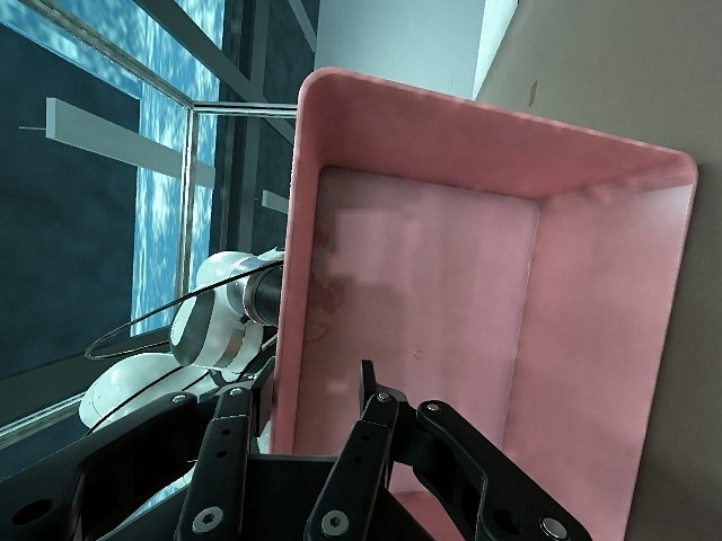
> The spot at pixel column 178, row 507 — depth?
~2.6 in
> Find the depth of the spot at pixel column 217, row 340.
~14.9 in
> Give me the range from the camera to the spot at pixel column 297, row 126.
~4.9 in
> What's the camera depth reading for the spot at pixel column 714, row 331?
~6.1 in
> how far away is the spot at pixel column 589, row 185 from the camera in this shot
~8.7 in
